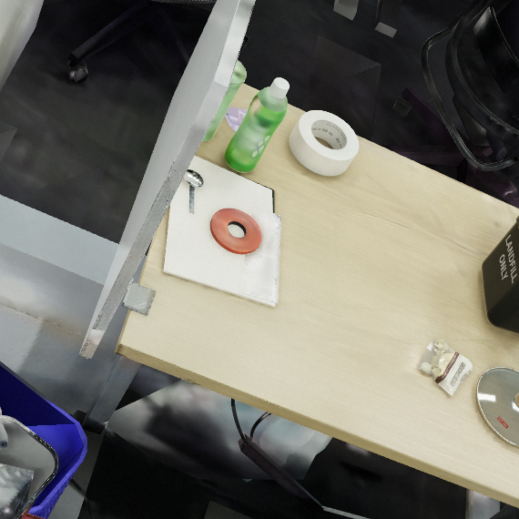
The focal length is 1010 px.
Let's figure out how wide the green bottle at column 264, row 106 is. 0.2 feet
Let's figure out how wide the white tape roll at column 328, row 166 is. 0.4 feet
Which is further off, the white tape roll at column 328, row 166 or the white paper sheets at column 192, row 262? the white tape roll
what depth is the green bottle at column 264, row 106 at 5.9 feet
